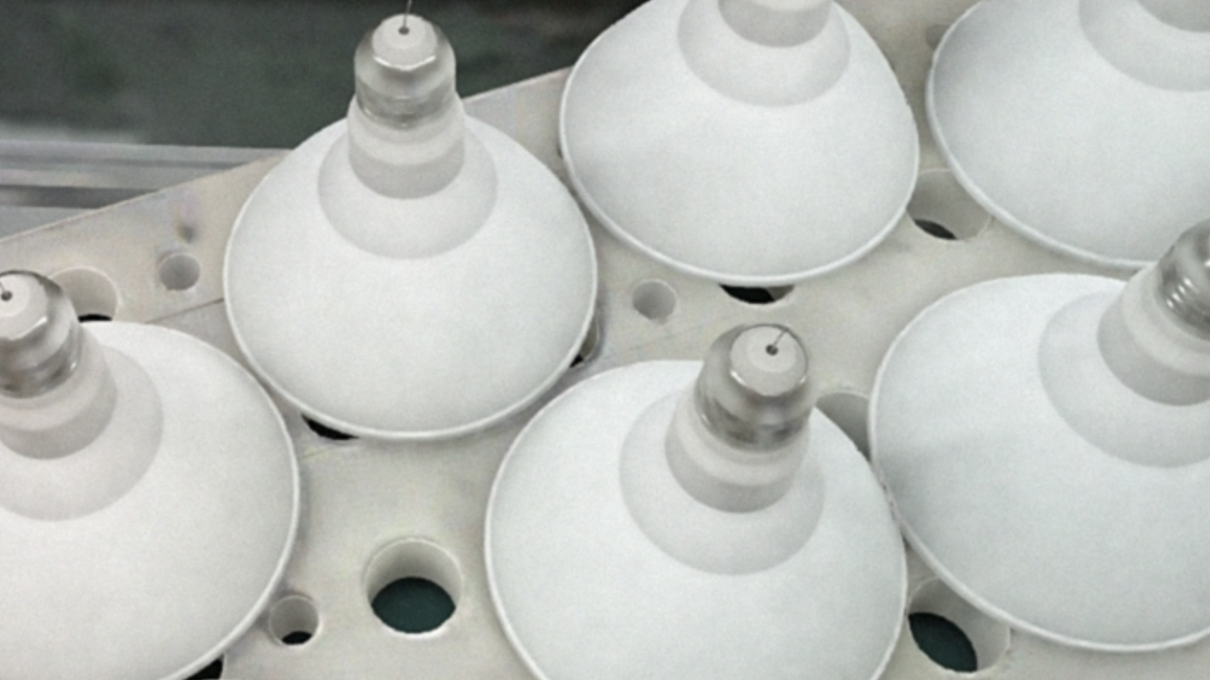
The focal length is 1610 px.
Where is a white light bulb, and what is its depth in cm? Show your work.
Position in the image: (366, 292)
Opposite edges: (254, 371), (529, 153)
Span in pixels = sqrt((529 - 254)^2 + (371 - 153)^2) = 351 px
Physical span: about 10.8 cm
Depth = focal length * physical span / span in pixels = 1610 * 10.8 / 351 = 49.5 cm
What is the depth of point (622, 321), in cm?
50.7
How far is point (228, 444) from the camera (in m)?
0.45
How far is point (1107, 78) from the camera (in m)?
0.50
